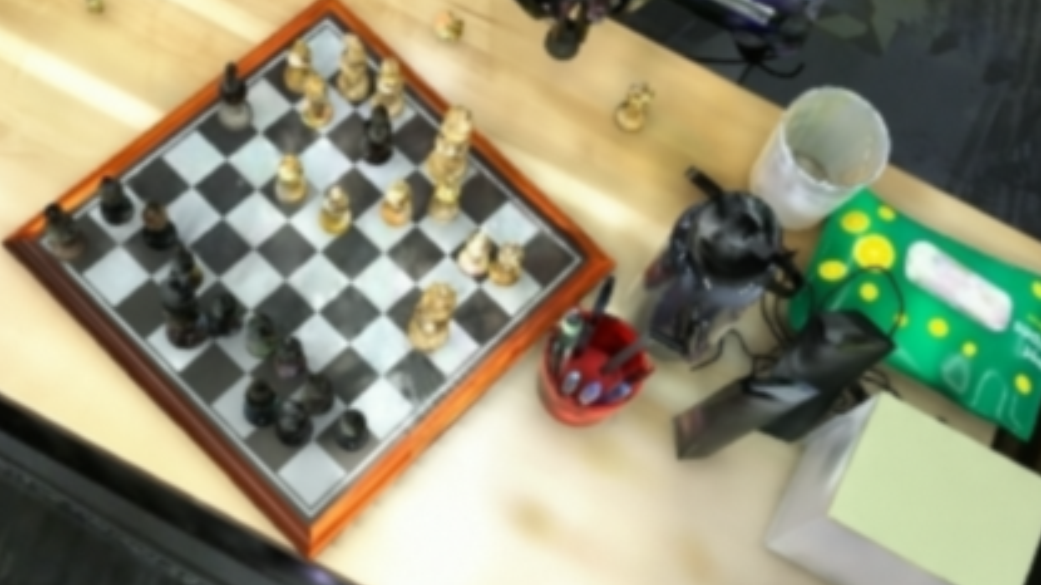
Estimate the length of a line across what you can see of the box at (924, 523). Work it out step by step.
True size: about 20.9 cm
Endpoints: (801, 457), (1025, 578)
Size in the image = sqrt((1025 - 801)^2 + (578 - 457)^2) = 255 px
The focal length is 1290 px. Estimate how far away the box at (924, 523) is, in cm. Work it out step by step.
Distance = focal length * true size / size in the image = 1290 * 20.9 / 255 = 105.7 cm
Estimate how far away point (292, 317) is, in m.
1.10
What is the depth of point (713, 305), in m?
1.01
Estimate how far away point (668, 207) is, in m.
1.22
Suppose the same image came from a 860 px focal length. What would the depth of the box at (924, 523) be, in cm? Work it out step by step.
Distance = focal length * true size / size in the image = 860 * 20.9 / 255 = 70.5 cm
